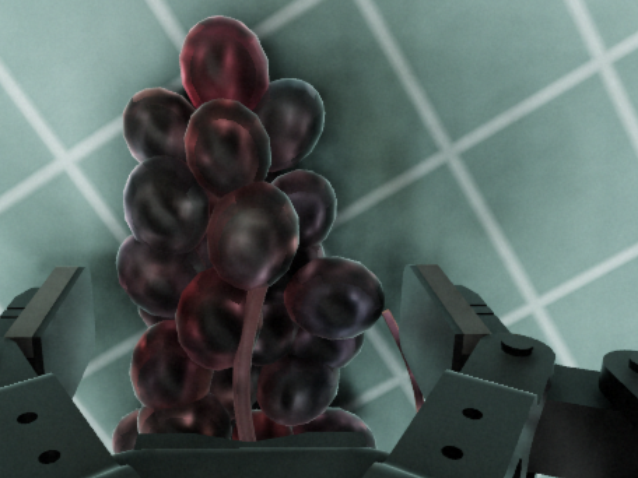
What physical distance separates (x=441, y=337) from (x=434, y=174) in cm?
4.6

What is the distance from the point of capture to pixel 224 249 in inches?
4.89

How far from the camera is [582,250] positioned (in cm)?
16.9

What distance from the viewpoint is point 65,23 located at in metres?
0.138

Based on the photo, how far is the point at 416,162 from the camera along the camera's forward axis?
15.7 centimetres

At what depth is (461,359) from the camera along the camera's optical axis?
0.398 feet

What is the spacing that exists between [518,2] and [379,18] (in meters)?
0.030

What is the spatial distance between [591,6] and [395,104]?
47 mm

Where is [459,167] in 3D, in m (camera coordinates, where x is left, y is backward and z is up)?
(-0.032, -0.159, 0.017)

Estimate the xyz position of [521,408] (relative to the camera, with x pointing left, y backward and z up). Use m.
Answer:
(-0.025, -0.088, -0.021)

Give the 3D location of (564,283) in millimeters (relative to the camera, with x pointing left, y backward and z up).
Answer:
(-60, -172, -11)

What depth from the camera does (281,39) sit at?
0.144 m

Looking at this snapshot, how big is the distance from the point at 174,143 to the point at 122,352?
0.207ft

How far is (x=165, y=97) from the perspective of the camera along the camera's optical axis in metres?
0.133

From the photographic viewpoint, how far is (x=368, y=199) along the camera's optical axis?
0.159 meters

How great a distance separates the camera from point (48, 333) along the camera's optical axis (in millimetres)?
115
